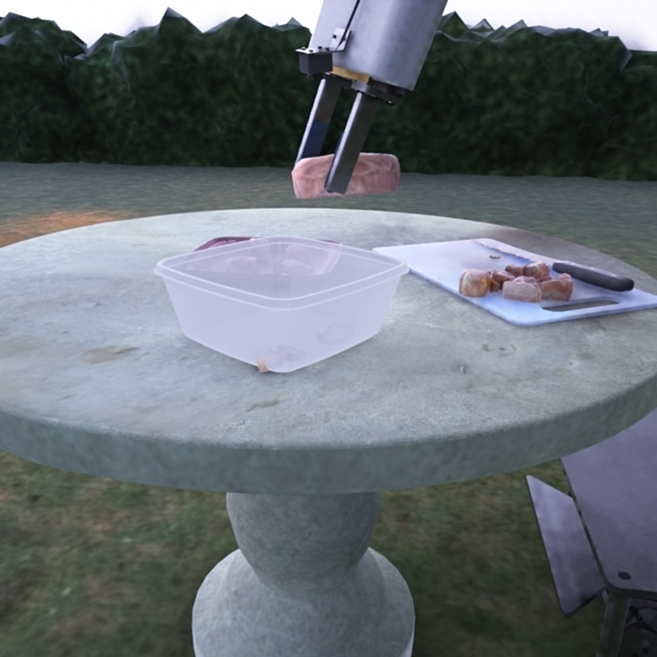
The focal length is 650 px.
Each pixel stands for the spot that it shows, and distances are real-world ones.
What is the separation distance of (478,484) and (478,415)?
95.0 centimetres

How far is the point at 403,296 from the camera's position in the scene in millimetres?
674

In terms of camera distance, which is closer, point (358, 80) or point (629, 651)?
point (358, 80)

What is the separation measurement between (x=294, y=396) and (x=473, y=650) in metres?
0.67

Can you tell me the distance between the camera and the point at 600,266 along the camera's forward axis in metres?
0.80

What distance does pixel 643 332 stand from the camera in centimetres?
58.3

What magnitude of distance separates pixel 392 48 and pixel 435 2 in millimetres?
48

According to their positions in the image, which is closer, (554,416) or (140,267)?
(554,416)

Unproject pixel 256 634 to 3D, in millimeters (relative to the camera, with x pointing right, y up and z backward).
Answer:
(-94, -397, -844)

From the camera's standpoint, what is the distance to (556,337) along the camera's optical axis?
56.8 centimetres

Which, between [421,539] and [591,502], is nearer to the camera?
[591,502]

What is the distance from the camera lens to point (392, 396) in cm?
45.4

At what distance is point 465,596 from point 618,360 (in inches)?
25.43

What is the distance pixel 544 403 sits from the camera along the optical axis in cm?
44.7

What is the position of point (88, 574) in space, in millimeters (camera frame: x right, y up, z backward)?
(-393, -402, -1062)

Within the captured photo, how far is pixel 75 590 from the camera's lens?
102.8 centimetres

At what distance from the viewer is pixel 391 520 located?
3.954 feet
